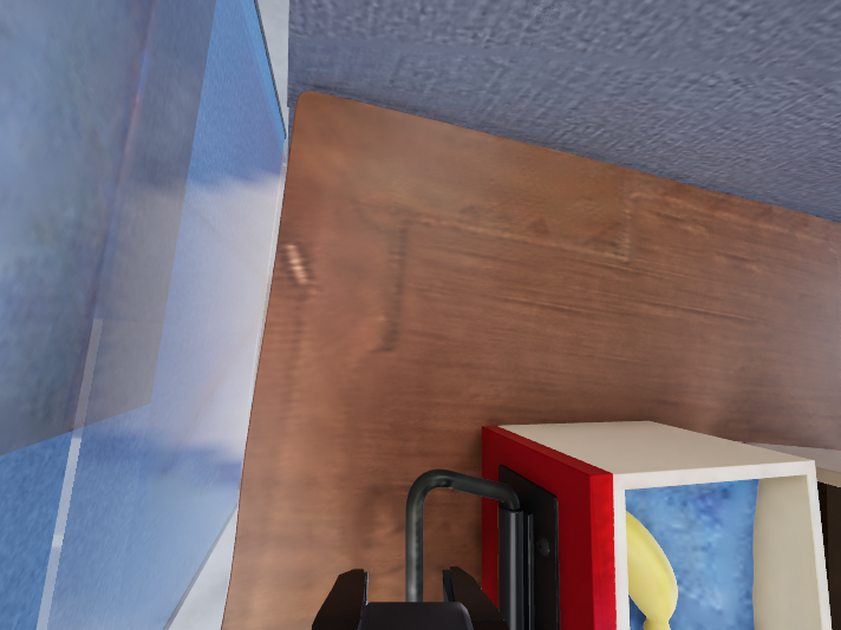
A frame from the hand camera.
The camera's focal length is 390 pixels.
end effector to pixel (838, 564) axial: 0.13 m
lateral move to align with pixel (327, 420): left: 0.04 m
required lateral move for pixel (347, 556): left
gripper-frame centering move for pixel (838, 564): right: 0.32 m, then down: 0.06 m
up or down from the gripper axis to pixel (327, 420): up
